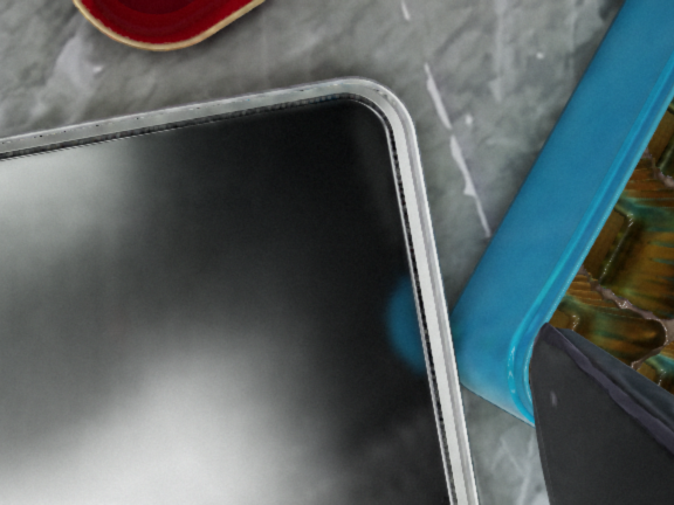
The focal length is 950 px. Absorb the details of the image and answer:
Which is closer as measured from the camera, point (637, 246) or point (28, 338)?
point (28, 338)

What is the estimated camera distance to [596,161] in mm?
311

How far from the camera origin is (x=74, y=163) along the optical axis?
306 mm

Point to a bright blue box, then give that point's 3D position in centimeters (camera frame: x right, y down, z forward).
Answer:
[527, 253], at (6.4, 0.0, 31.9)

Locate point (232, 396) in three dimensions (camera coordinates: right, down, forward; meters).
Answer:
(-0.036, 0.050, 0.327)

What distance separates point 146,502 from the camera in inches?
12.65

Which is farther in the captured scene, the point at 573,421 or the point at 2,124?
the point at 2,124

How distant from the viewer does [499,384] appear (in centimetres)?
30.5

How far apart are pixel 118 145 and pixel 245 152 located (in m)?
0.042

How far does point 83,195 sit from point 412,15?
13.0 cm

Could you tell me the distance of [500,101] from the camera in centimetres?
34.6

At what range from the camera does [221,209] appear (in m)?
0.321

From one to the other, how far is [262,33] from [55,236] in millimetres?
98

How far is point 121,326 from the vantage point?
1.032 ft

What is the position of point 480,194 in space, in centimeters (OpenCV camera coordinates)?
(5.2, -2.1, 34.7)

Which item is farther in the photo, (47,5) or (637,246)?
(637,246)

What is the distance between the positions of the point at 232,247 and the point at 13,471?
0.340 feet

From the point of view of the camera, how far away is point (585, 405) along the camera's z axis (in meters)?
0.126
